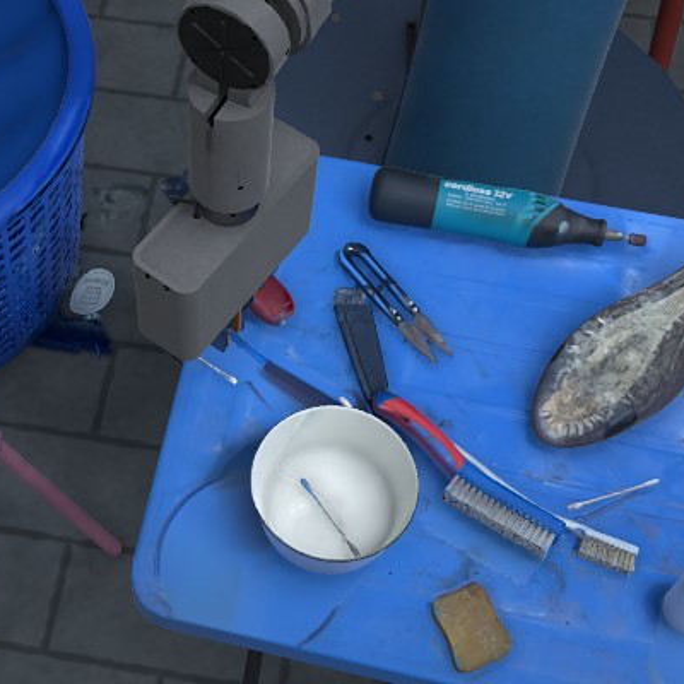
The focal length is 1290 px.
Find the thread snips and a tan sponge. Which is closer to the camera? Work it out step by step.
Thread snips: pixel (428, 330), depth ≈ 98.3 cm
Tan sponge: pixel (474, 636), depth ≈ 86.1 cm
Compare the depths: 86.1 < 98.3
Answer: tan sponge
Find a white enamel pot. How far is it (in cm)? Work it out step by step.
Location: (334, 464)
Opposite edges: (272, 427), (390, 545)
Apparent size = √((390 - 272)² + (545 - 427)²) = 167 px
Actual size ≈ 11.2 cm
Depth = focal length × actual size / apparent size = 1290 × 11.2 / 167 = 86.5 cm
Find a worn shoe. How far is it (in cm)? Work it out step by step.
Location: (638, 361)
Opposite edges: (620, 299), (678, 394)
Apparent size = √((678 - 620)² + (394 - 299)²) = 111 px
Actual size ≈ 8.0 cm
Depth = focal length × actual size / apparent size = 1290 × 8.0 / 111 = 93.0 cm
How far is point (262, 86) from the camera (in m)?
0.65
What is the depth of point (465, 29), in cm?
106.3
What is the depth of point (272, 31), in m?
0.63
